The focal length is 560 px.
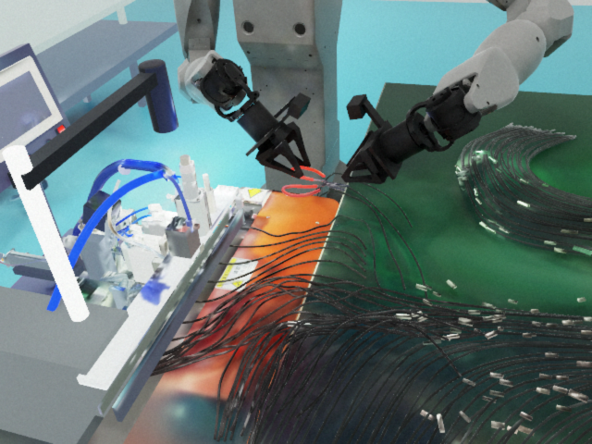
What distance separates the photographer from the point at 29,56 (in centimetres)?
103.0

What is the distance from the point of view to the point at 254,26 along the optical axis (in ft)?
4.02

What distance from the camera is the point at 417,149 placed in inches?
34.79

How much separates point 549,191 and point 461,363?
472mm

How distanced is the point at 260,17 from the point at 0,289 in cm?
76.1

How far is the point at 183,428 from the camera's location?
716mm

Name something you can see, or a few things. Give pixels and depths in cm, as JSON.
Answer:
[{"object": "red handled scissors", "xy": [334, 185], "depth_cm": 100.4}, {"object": "blue air tube", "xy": [118, 195], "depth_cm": 84.5}]

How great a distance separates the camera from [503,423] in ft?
2.24

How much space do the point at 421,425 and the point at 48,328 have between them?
50.2 cm

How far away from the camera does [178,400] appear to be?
0.75 m

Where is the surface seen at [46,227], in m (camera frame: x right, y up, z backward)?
(-0.297, -0.006, -0.660)

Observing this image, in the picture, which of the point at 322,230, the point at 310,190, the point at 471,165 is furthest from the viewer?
the point at 310,190

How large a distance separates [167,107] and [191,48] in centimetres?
55.1

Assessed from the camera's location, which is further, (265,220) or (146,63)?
(265,220)

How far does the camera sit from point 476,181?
1.11 m

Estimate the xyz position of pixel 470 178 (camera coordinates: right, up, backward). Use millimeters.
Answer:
(354, 87, -1127)

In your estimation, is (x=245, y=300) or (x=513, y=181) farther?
(x=513, y=181)

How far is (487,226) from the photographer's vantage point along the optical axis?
100.3cm
